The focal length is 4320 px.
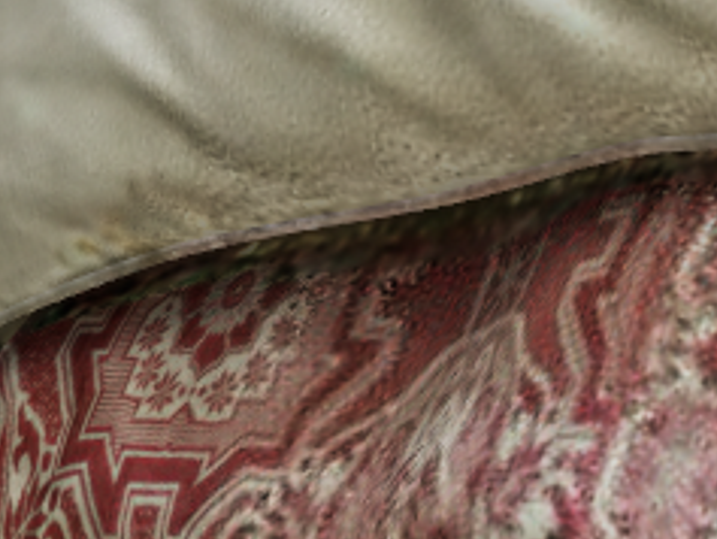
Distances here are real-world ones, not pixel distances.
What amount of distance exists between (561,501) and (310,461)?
0.475ft

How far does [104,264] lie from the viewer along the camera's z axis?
4.962 feet

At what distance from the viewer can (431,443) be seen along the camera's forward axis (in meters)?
1.391

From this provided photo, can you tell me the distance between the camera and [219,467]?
1459 mm

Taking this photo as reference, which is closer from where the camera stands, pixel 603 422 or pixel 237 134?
pixel 603 422

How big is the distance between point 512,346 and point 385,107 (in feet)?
0.307

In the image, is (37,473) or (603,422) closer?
(603,422)

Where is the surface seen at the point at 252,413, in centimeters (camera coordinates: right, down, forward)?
(-3.6, 4.9, 146.6)

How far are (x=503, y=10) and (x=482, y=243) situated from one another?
0.102 meters

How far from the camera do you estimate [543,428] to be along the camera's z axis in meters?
1.340

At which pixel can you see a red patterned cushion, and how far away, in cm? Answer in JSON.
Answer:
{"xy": [349, 395], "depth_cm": 145.0}

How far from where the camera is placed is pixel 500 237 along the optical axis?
144.2 centimetres

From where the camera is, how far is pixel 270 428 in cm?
145.8

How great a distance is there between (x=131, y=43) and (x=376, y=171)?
0.378 feet

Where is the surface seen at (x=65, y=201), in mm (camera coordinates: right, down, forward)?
(-103, -24, 1509)

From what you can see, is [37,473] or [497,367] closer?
[497,367]

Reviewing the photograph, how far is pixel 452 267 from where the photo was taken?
145.4 centimetres

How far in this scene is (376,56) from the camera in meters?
1.412
